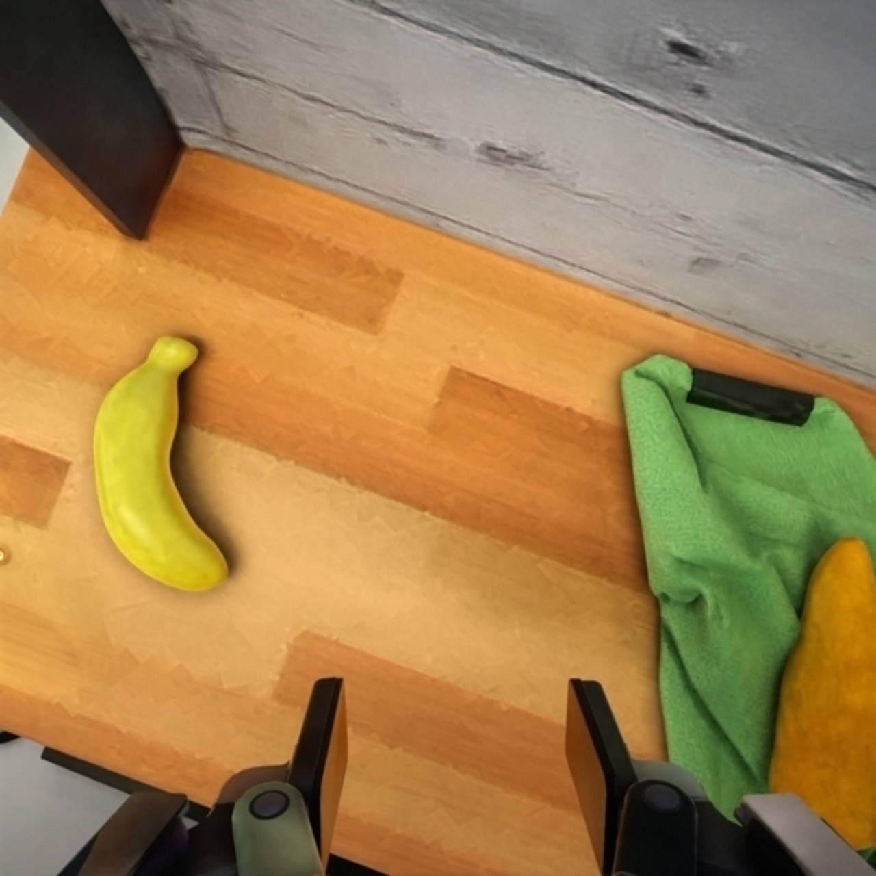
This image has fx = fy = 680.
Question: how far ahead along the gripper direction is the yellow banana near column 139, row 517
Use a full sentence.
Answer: The approach-axis offset between the TCP and the yellow banana near column 139, row 517 is 7.9 centimetres.

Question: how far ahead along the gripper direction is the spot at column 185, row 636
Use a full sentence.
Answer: The approach-axis offset between the TCP and the spot at column 185, row 636 is 9.8 centimetres.

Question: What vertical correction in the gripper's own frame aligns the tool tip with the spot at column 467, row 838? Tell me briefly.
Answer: Move the gripper 10.8 centimetres down.

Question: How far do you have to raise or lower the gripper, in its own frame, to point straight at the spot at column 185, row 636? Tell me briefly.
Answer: Move 3.2 centimetres down.

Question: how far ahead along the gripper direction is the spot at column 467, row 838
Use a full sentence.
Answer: The approach-axis offset between the TCP and the spot at column 467, row 838 is 7.9 centimetres.

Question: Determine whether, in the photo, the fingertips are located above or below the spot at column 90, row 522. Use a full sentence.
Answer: In the photo, the fingertips are below the spot at column 90, row 522.

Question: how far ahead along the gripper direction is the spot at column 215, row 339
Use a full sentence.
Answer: The approach-axis offset between the TCP and the spot at column 215, row 339 is 13.0 centimetres.

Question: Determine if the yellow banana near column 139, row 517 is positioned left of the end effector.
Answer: yep

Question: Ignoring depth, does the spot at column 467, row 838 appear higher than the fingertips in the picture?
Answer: Nope.

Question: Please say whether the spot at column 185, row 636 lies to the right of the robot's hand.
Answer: nope

